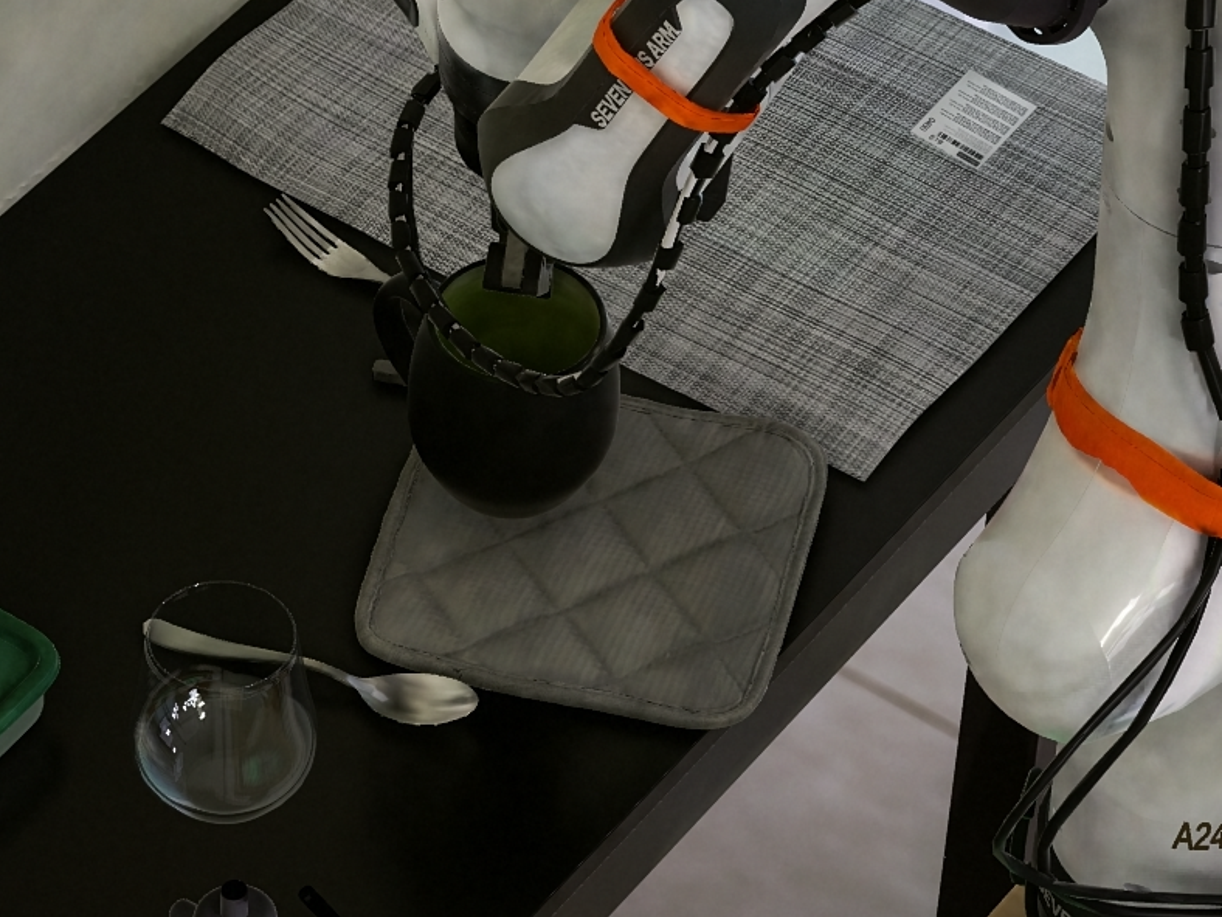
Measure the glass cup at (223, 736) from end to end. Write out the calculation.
True size ≈ 11.5 cm
Endpoints: (223, 580), (223, 825)
Size in the image = 825 − 580 = 245 px
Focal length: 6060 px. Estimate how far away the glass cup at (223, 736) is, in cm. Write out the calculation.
Distance from the camera = focal length × true size ÷ size in the image = 6060 × 11.5 ÷ 245 = 284.4 cm
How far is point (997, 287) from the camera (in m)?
3.152
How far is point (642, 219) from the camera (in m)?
2.642
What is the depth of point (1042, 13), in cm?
232.0
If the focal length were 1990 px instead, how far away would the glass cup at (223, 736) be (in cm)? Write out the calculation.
Distance from the camera = focal length × true size ÷ size in the image = 1990 × 11.5 ÷ 245 = 93.4 cm
